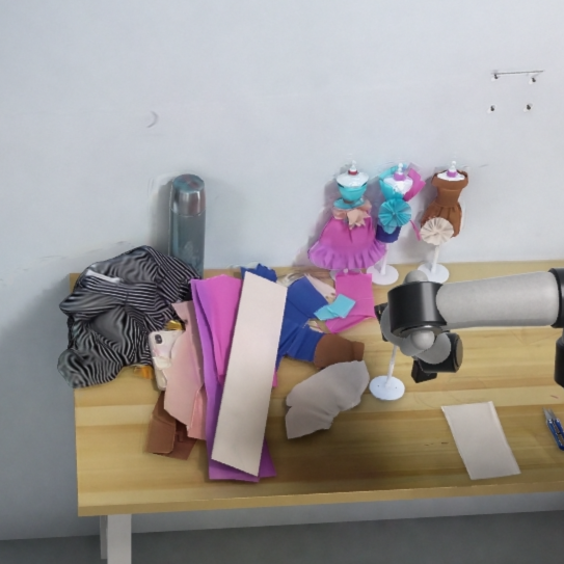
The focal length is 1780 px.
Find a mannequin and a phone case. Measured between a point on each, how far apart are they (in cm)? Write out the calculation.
Mannequin: pixel (449, 191), depth: about 331.9 cm
Phone case: pixel (161, 341), depth: about 321.2 cm
Gap across the image: about 59.1 cm
Depth gap = 331.9 - 321.2 = 10.7 cm
Distance = sqrt(gap across the image^2 + depth gap^2) = sqrt(59.1^2 + 10.7^2) = 60.1 cm
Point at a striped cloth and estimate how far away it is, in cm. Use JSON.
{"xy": [111, 324], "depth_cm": 319.3}
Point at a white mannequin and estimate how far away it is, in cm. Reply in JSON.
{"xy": [381, 388], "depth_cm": 318.3}
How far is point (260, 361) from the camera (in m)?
3.150
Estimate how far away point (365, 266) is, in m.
3.375
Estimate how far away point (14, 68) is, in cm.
306.7
